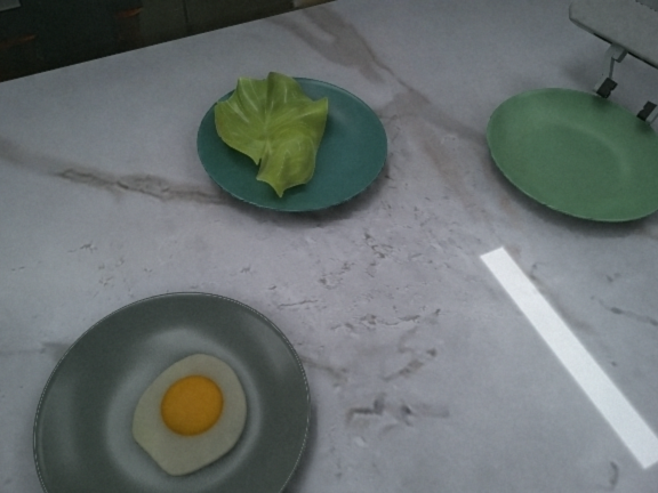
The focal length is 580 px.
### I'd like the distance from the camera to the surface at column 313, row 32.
68.4 centimeters

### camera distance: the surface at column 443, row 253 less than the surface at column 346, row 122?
Yep

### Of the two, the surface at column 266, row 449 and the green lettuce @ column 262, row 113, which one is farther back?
The green lettuce @ column 262, row 113

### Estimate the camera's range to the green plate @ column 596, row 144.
59.4 centimeters

